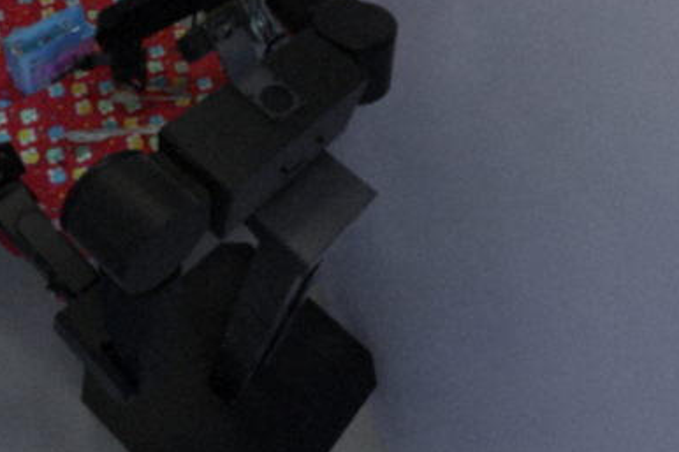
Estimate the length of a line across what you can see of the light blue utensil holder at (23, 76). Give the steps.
Actual size ≈ 13.3 cm
Edge pixels: (37, 21), (64, 77)
Size in pixels = sqrt((64 - 37)^2 + (77 - 21)^2) = 62 px
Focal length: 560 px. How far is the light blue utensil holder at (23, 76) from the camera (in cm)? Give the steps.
Depth = focal length * actual size / size in pixels = 560 * 13.3 / 62 = 120.1 cm
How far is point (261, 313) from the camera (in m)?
0.91
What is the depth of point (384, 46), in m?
0.75
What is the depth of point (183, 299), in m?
1.55
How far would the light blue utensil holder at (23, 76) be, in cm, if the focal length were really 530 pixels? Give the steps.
Depth = focal length * actual size / size in pixels = 530 * 13.3 / 62 = 113.7 cm
